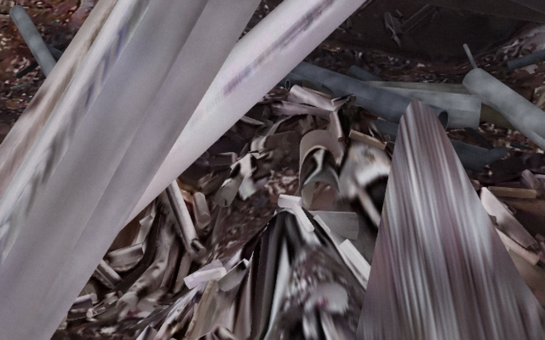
At what distance from the camera does the scrap pipe located at (x=320, y=170) appear? Reply in plain English.
Answer:
It's about 134.1 centimeters away.
Is point (x=25, y=181) less than 40 centimeters away from where the picture was taken?
Answer:
No.
Estimate depth: point (x=134, y=4). Reply in plain English.
Answer:
Maybe 106.7 centimeters.
